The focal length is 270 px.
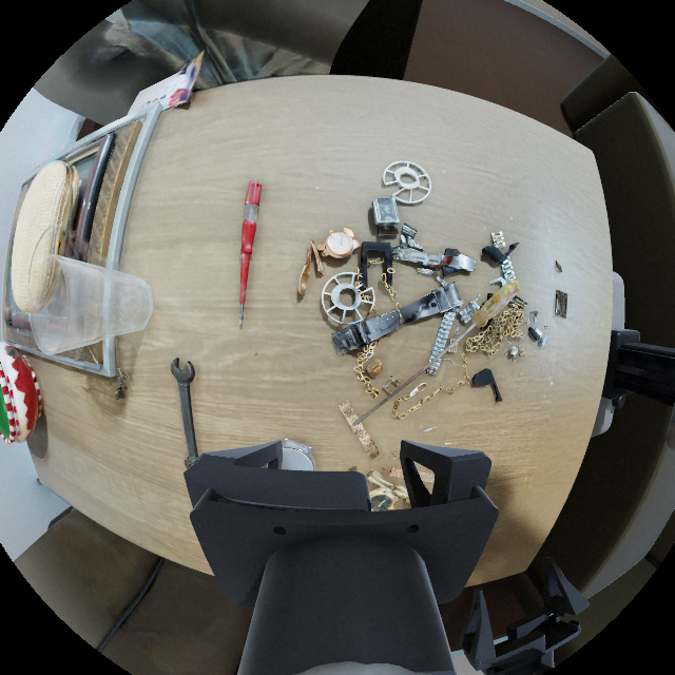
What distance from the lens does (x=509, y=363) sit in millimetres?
234

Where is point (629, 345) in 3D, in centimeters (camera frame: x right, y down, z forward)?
(63.3, 1.7, 34.5)

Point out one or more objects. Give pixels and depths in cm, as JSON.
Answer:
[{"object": "beige case", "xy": [50, 225], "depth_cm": 16.5}, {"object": "long yellow handled screwdriver", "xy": [499, 296], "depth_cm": 21.2}, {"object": "clear cup", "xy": [109, 305], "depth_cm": 16.6}, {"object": "long gold chain", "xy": [517, 311], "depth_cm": 22.3}, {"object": "silver watch band", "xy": [447, 300], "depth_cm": 22.4}]

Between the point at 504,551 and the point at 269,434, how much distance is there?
0.382 metres

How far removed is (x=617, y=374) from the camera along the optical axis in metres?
0.375

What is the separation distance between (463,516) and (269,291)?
21.8 cm

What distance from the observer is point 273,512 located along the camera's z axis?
70 mm

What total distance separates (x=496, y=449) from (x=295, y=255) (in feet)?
0.934

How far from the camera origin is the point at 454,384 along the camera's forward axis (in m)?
0.237

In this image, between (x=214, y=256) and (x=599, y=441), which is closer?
(x=214, y=256)

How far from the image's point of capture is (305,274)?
225 millimetres

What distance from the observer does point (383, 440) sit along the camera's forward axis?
0.244 m

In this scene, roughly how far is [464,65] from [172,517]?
1.464 meters

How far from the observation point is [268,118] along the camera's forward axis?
217 millimetres

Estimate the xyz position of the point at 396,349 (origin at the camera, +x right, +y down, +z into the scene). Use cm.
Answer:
(5.1, 1.1, 23.5)

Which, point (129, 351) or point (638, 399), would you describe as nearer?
point (129, 351)

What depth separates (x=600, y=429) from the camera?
475 millimetres

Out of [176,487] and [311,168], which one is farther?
[176,487]
